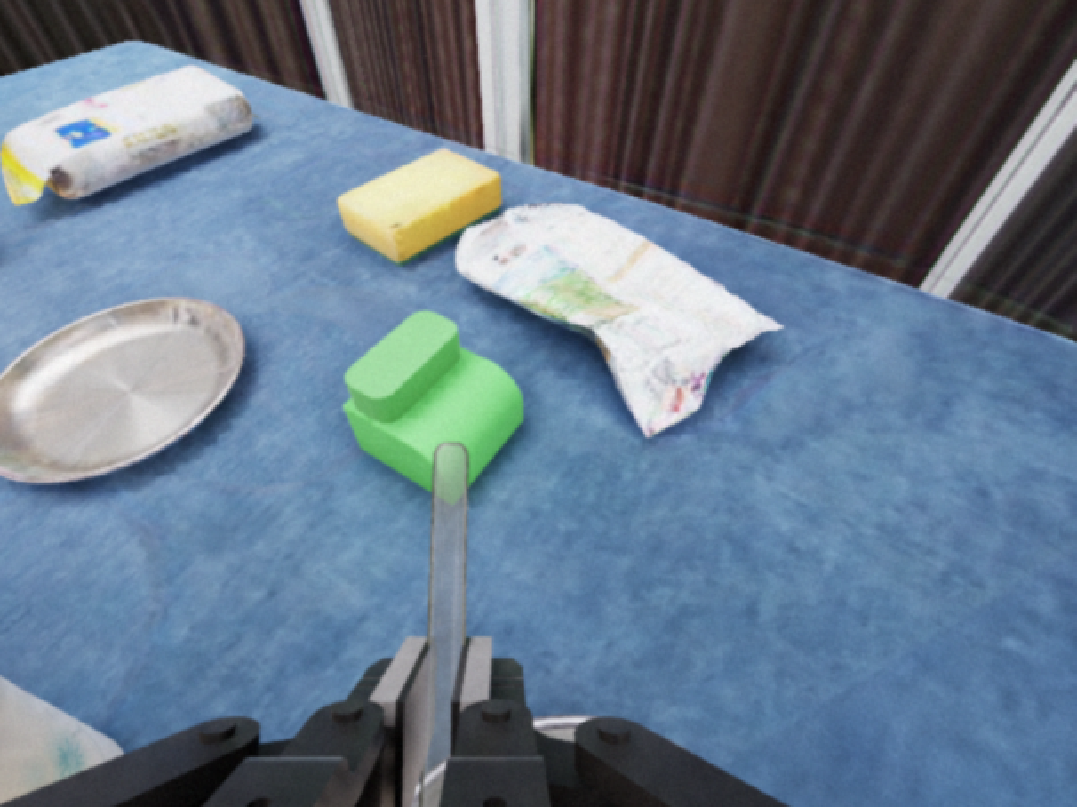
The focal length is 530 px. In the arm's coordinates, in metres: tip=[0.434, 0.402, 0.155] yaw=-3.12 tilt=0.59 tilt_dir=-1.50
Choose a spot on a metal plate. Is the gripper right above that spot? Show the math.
Metal plate: pixel (164, 388)
Where the gripper would land: (476, 746)
Error right in the image: about -0.190 m
Error up in the image: about 0.175 m
Image right, in the arm's axes = (cos(yaw), sin(yaw)) = (cos(-3.12), sin(-3.12)) = (-1.000, -0.022)
Image up, in the arm's axes = (-sin(yaw), cos(yaw)) = (0.022, -1.000)
Move = error right * image right + error up * image up = -0.190 * (-1.000, -0.022) + 0.175 * (0.022, -1.000) = (0.194, -0.171) m
Target = tip + move = (0.434, 0.402) + (0.194, -0.171) = (0.628, 0.231) m
Length of the move = sqrt(0.194^2 + (-0.171)^2) = 0.259 m
Lined up (within 0.02 m)? 0.259 >= 0.02, so no
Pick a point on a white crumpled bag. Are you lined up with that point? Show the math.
White crumpled bag: pixel (647, 317)
Where the gripper would land: (476, 746)
Error right in the image: about 0.089 m
Error up in the image: about 0.195 m
Image right, in the arm's axes = (cos(yaw), sin(yaw)) = (cos(-3.12), sin(-3.12)) = (-1.000, -0.022)
Image up, in the arm's axes = (-sin(yaw), cos(yaw)) = (0.022, -1.000)
Move = error right * image right + error up * image up = 0.089 * (-1.000, -0.022) + 0.195 * (0.022, -1.000) = (-0.085, -0.197) m
Target = tip + move = (0.434, 0.402) + (-0.085, -0.197) = (0.349, 0.205) m
Length of the move = sqrt((-0.085)^2 + (-0.197)^2) = 0.215 m
Lined up (within 0.02 m)? 0.215 >= 0.02, so no
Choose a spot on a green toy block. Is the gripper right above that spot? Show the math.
Green toy block: pixel (414, 379)
Where the gripper would land: (476, 746)
Error right in the image: about -0.030 m
Error up in the image: about 0.134 m
Image right, in the arm's axes = (cos(yaw), sin(yaw)) = (cos(-3.12), sin(-3.12)) = (-1.000, -0.022)
Image up, in the arm's axes = (-sin(yaw), cos(yaw)) = (0.022, -1.000)
Move = error right * image right + error up * image up = -0.030 * (-1.000, -0.022) + 0.134 * (0.022, -1.000) = (0.033, -0.133) m
Target = tip + move = (0.434, 0.402) + (0.033, -0.133) = (0.467, 0.269) m
Length of the move = sqrt(0.033^2 + (-0.133)^2) = 0.137 m
Lined up (within 0.02 m)? 0.137 >= 0.02, so no
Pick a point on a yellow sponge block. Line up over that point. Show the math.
Yellow sponge block: pixel (404, 198)
Where the gripper would land: (476, 746)
Error right in the image: about -0.064 m
Error up in the image: about 0.328 m
Image right, in the arm's axes = (cos(yaw), sin(yaw)) = (cos(-3.12), sin(-3.12)) = (-1.000, -0.022)
Image up, in the arm's axes = (-sin(yaw), cos(yaw)) = (0.022, -1.000)
Move = error right * image right + error up * image up = -0.064 * (-1.000, -0.022) + 0.328 * (0.022, -1.000) = (0.071, -0.327) m
Target = tip + move = (0.434, 0.402) + (0.071, -0.327) = (0.505, 0.075) m
Length of the move = sqrt(0.071^2 + (-0.327)^2) = 0.335 m
Already lined up (within 0.02 m)? 0.335 >= 0.02, so no
